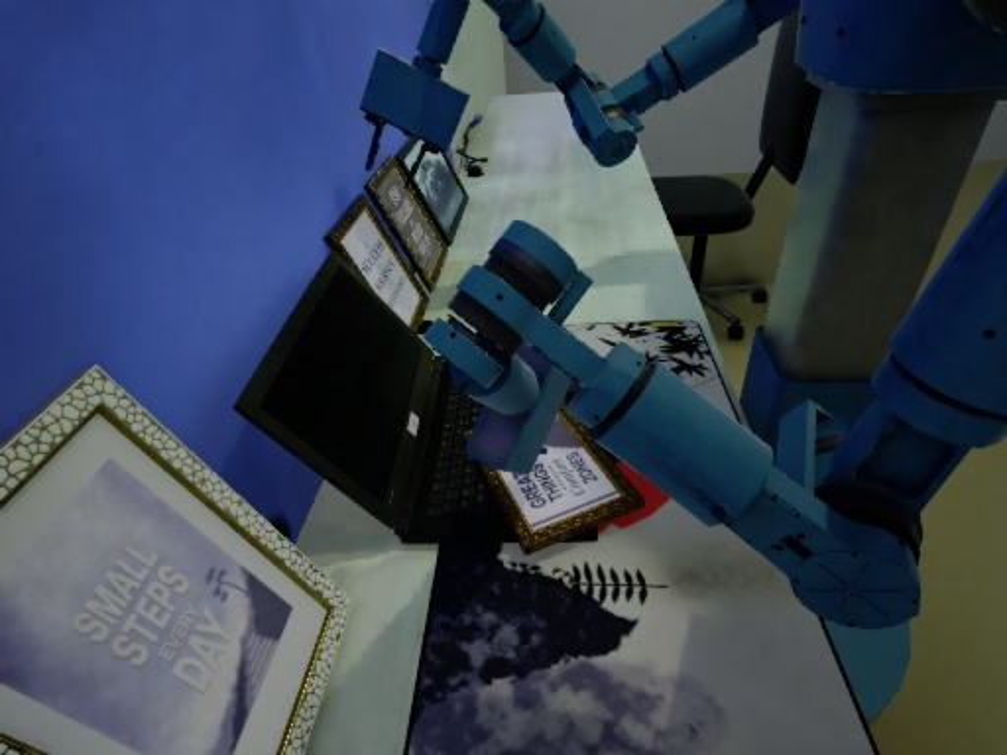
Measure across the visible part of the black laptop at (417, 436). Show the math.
Actual span ≈ 32.5 cm
Edge pixels: (281, 328), (495, 498)
Span in pixels = sqrt((495 - 281)^2 + (498 - 328)^2) = 273 px
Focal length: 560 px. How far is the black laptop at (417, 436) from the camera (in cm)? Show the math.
Depth = focal length * actual span / span in pixels = 560 * 32.5 / 273 = 66.7 cm
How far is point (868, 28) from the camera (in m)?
0.483
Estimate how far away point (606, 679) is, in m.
0.528
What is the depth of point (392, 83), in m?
0.814
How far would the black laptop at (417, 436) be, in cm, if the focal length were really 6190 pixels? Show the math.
Depth = focal length * actual span / span in pixels = 6190 * 32.5 / 273 = 736.9 cm
